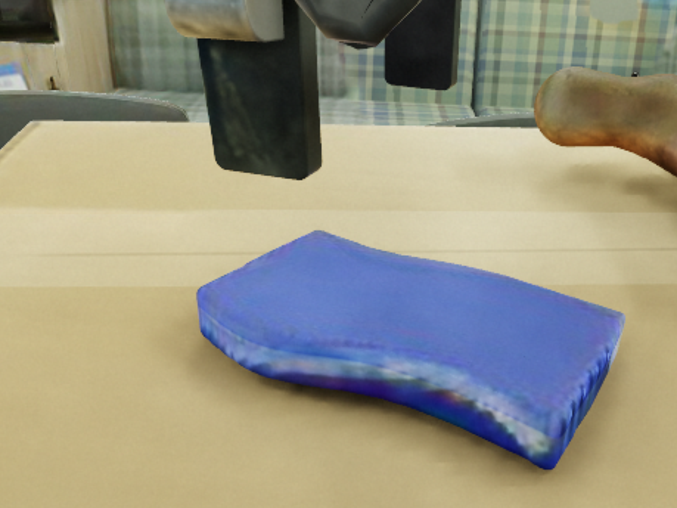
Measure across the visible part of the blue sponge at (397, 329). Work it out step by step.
Physical size: about 11.5 cm
Edges: (227, 273), (597, 395)
Size in pixels = sqrt((597 - 227)^2 + (395 - 273)^2) = 390 px
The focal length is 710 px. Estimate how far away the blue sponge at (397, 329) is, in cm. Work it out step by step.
Depth = focal length * physical size / size in pixels = 710 * 11.5 / 390 = 20.9 cm
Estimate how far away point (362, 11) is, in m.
0.08
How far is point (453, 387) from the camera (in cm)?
18.0
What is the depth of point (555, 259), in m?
0.28
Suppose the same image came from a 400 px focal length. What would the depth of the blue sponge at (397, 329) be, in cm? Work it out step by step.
Depth = focal length * physical size / size in pixels = 400 * 11.5 / 390 = 11.8 cm
